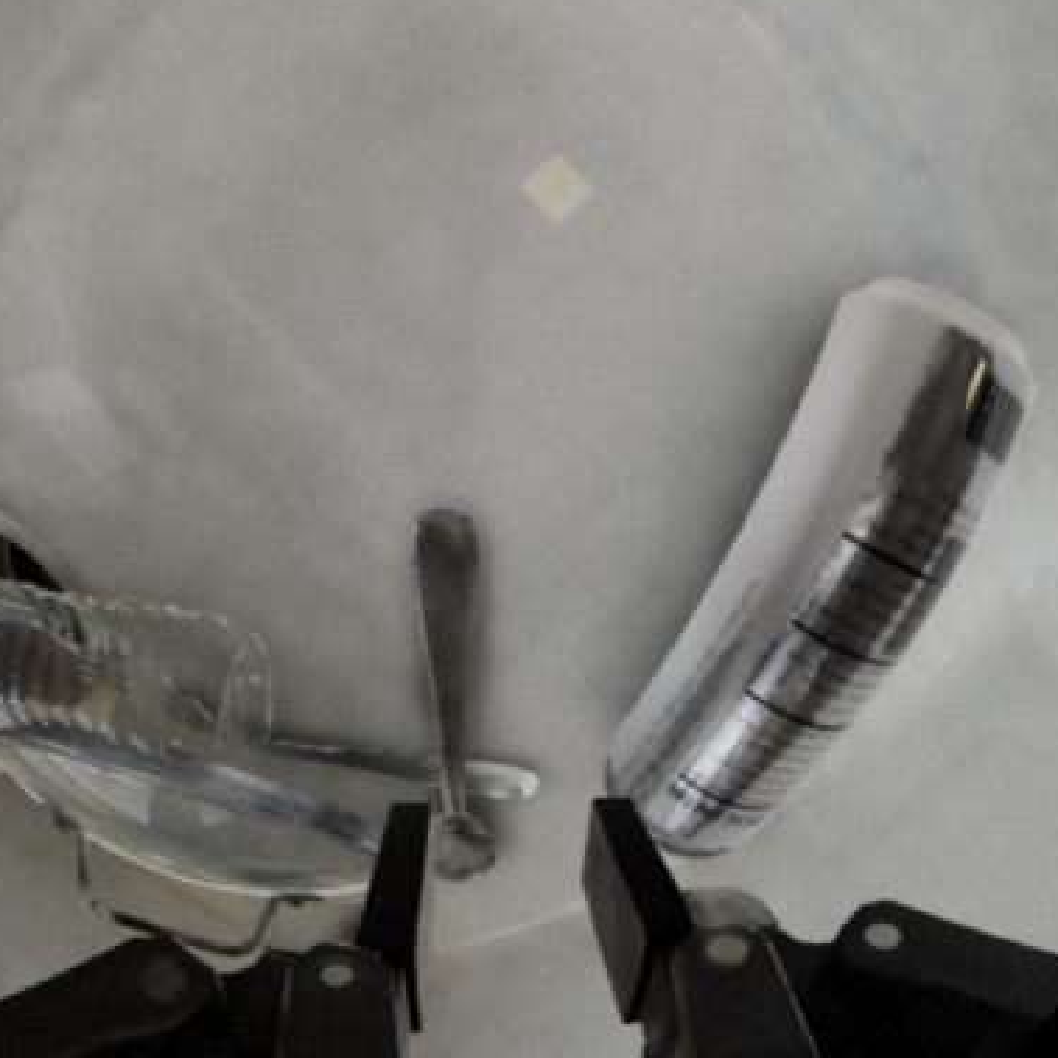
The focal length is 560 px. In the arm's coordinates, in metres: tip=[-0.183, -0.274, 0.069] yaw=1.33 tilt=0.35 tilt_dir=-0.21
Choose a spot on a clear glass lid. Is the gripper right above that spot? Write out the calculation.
Clear glass lid: pixel (194, 810)
Spot straight below the gripper: (493, 612)
Offset right in the image ≈ -0.080 m
Offset up in the image ≈ -0.032 m
Image right, in the arm's axes = (cos(yaw), sin(yaw)) = (cos(1.33), sin(1.33)) = (0.238, 0.971)
Image up, in the arm's axes = (-sin(yaw), cos(yaw)) = (-0.971, 0.238)
Move = offset right * image right + offset up * image up = -0.080 * (0.238, 0.971) + (-0.032) * (-0.971, 0.238) = (0.012, -0.085) m
Goal = tip + move = (-0.183, -0.274) + (0.012, -0.085) = (-0.171, -0.359) m
Distance to move = sqrt(0.012^2 + (-0.085)^2) = 0.086 m
Lined up (within 0.02 m)? 0.086 >= 0.02, so no
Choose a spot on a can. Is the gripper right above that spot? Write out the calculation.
Can: pixel (709, 734)
Spot straight below the gripper: (493, 612)
Offset right in the image ≈ 0.050 m
Offset up in the image ≈ -0.007 m
Image right, in the arm's axes = (cos(yaw), sin(yaw)) = (cos(1.33), sin(1.33)) = (0.238, 0.971)
Image up, in the arm's axes = (-sin(yaw), cos(yaw)) = (-0.971, 0.238)
Move = offset right * image right + offset up * image up = 0.050 * (0.238, 0.971) + (-0.007) * (-0.971, 0.238) = (0.019, 0.047) m
Goal = tip + move = (-0.183, -0.274) + (0.019, 0.047) = (-0.164, -0.227) m
Distance to move = sqrt(0.019^2 + 0.047^2) = 0.051 m
Lined up (within 0.02 m)? 0.051 >= 0.02, so no
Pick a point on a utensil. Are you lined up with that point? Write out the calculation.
Utensil: pixel (401, 762)
Spot straight below the gripper: (493, 612)
Offset right in the image ≈ -0.031 m
Offset up in the image ≈ -0.064 m
Image right, in the arm's axes = (cos(yaw), sin(yaw)) = (cos(1.33), sin(1.33)) = (0.238, 0.971)
Image up, in the arm's axes = (-sin(yaw), cos(yaw)) = (-0.971, 0.238)
Move = offset right * image right + offset up * image up = -0.031 * (0.238, 0.971) + (-0.064) * (-0.971, 0.238) = (0.055, -0.045) m
Goal = tip + move = (-0.183, -0.274) + (0.055, -0.045) = (-0.128, -0.319) m
Distance to move = sqrt(0.055^2 + (-0.045)^2) = 0.071 m
Lined up (within 0.02 m)? 0.071 >= 0.02, so no
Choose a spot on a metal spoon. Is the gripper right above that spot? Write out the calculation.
Metal spoon: pixel (468, 843)
Spot straight below the gripper: (493, 612)
Offset right in the image ≈ -0.008 m
Offset up in the image ≈ -0.116 m
Image right, in the arm's axes = (cos(yaw), sin(yaw)) = (cos(1.33), sin(1.33)) = (0.238, 0.971)
Image up, in the arm's axes = (-sin(yaw), cos(yaw)) = (-0.971, 0.238)
Move = offset right * image right + offset up * image up = -0.008 * (0.238, 0.971) + (-0.116) * (-0.971, 0.238) = (0.111, -0.035) m
Goal = tip + move = (-0.183, -0.274) + (0.111, -0.035) = (-0.072, -0.309) m
Distance to move = sqrt(0.111^2 + (-0.035)^2) = 0.116 m
Lined up (within 0.02 m)? 0.116 >= 0.02, so no
